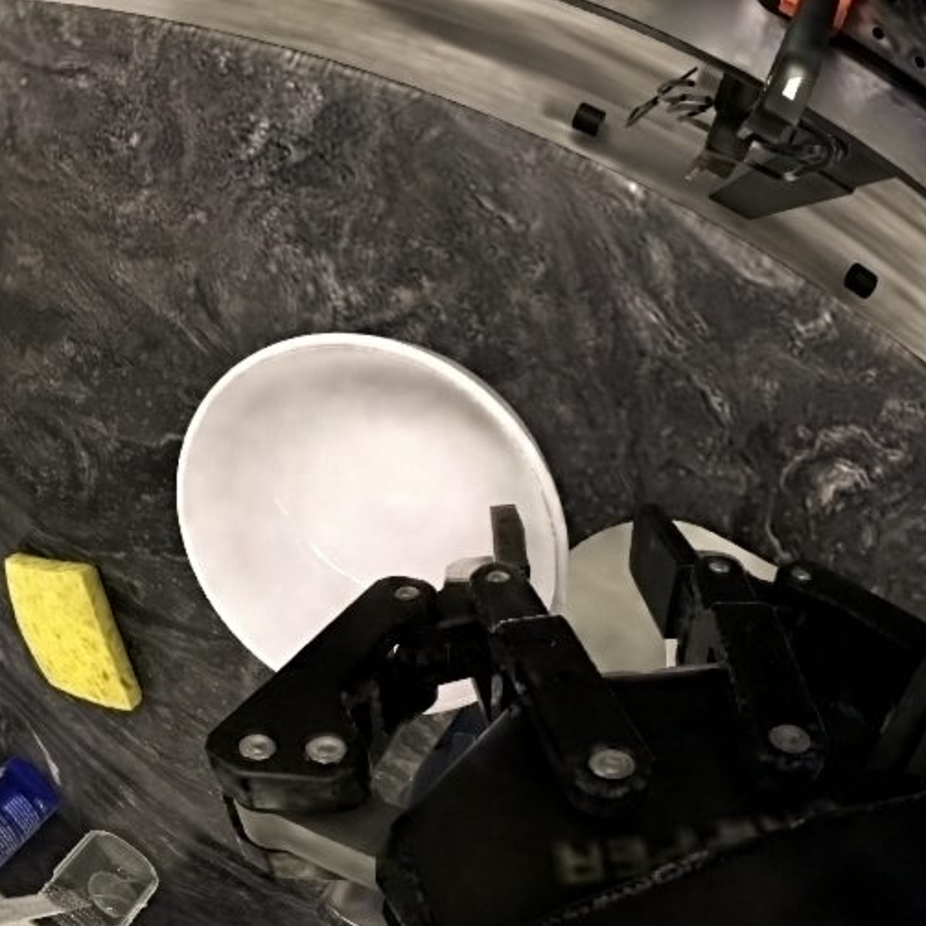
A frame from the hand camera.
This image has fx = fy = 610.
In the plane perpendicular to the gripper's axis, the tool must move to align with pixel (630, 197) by 1.9 centimetres right and 9.5 centimetres up.
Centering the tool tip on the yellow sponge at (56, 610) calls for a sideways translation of 23.9 centimetres left.
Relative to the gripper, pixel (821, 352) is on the right.
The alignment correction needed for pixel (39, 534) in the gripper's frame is 25.9 centimetres left and 5.4 centimetres down.
